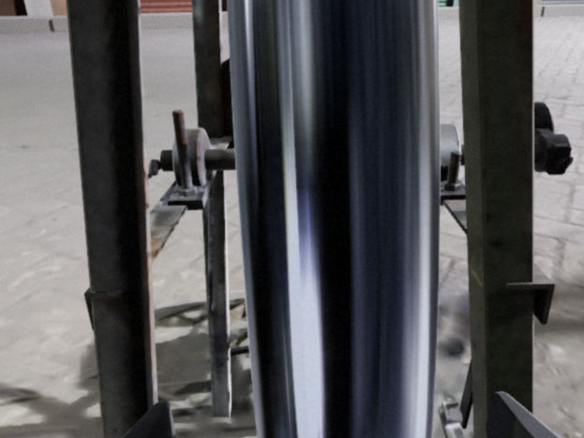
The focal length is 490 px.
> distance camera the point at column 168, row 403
4.9 inches
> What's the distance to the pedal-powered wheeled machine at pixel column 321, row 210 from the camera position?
4.1 inches
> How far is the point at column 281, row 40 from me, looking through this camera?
4.1 inches
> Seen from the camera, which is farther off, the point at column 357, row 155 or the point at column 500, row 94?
The point at column 500, row 94
